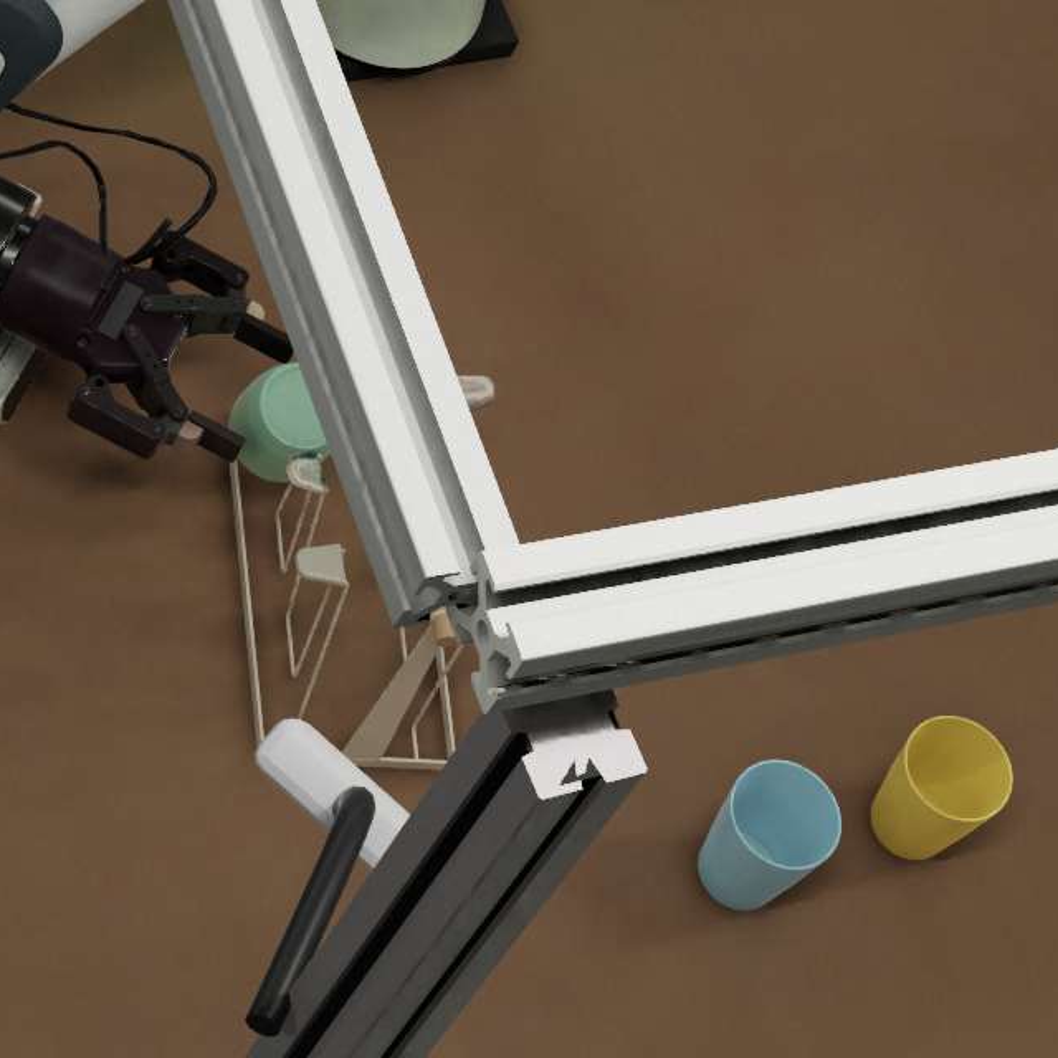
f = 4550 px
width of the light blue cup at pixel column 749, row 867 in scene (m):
0.07
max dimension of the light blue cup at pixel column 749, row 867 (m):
0.10
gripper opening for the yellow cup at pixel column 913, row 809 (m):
0.07
